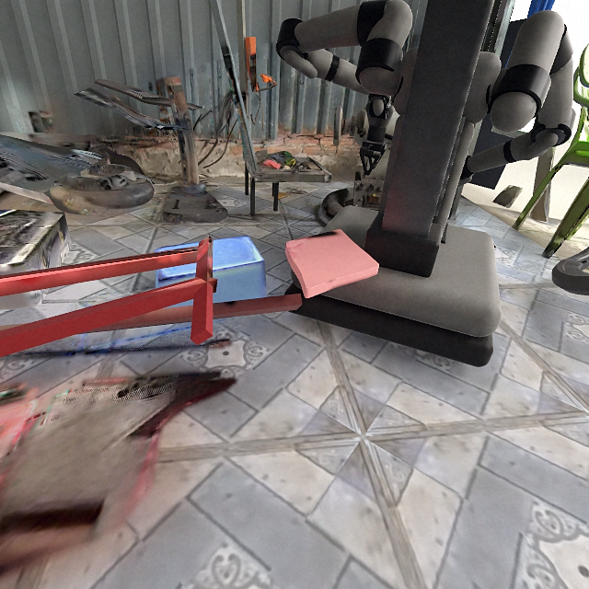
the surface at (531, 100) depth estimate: 72.4 cm.
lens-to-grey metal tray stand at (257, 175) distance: 145.2 cm.
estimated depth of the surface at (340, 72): 103.5 cm.
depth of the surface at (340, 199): 165.5 cm.
